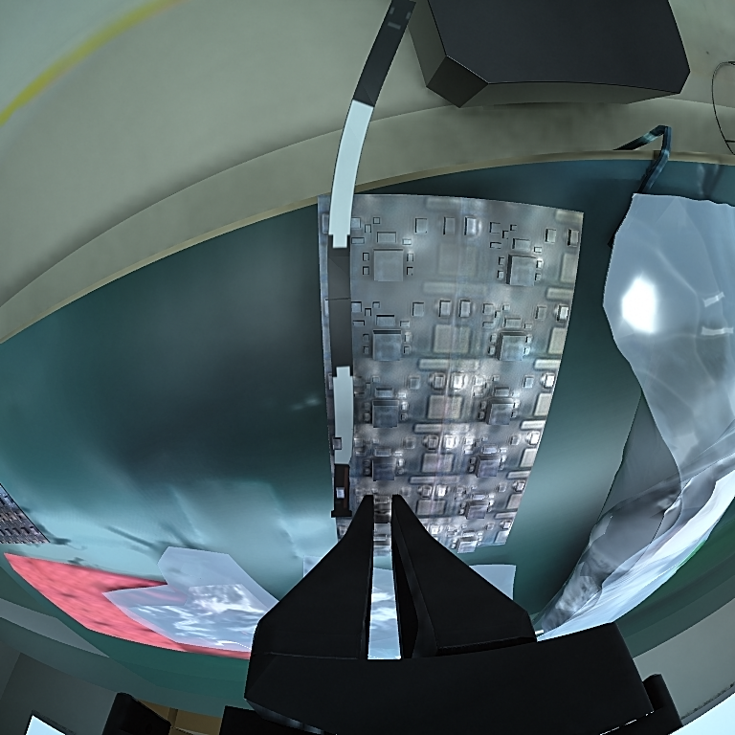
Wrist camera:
Which one is closer to the lens, the cord seen at (648, 139) or the surface at (429, 240), in this image?
surface at (429, 240)
Calculate the distance from the surface at (214, 189) to the cord seen at (648, 139). [cm]
89.2
If I'm looking through this camera, how far away is the surface at (642, 187) in cm?
11.6
The surface at (451, 66) is less than 120 cm from camera, true? Return a boolean.
True
